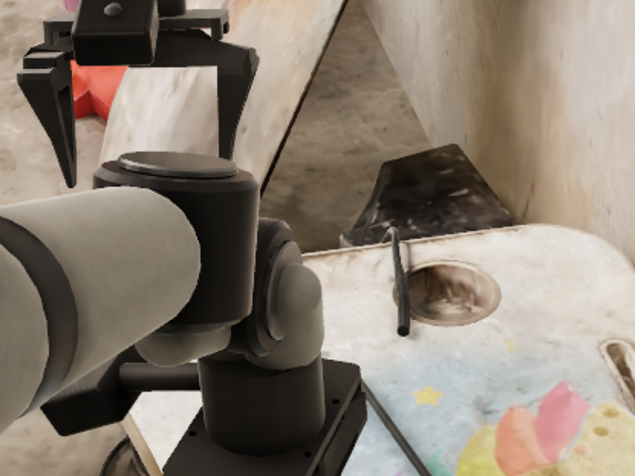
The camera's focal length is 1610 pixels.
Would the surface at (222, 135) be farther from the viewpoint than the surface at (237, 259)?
Yes.
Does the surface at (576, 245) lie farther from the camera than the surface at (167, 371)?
Yes.
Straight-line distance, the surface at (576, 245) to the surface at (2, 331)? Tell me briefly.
82.7 centimetres
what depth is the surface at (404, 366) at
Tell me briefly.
Roughly 109.0 centimetres.
